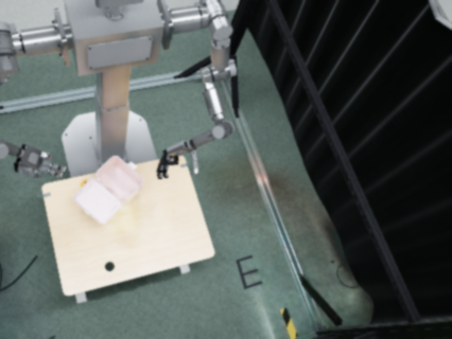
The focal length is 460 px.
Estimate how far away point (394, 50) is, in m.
2.02
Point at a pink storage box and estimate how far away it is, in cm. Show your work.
Location: (122, 175)
Endpoints: (87, 212), (134, 165)
Apparent span = √((134 - 87)² + (212 - 165)²) = 66 px
Actual span ≈ 34.7 cm
Depth = focal length · actual span / apparent span = 460 · 34.7 / 66 = 241.8 cm
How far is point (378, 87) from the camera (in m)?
2.20
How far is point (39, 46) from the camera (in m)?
1.58
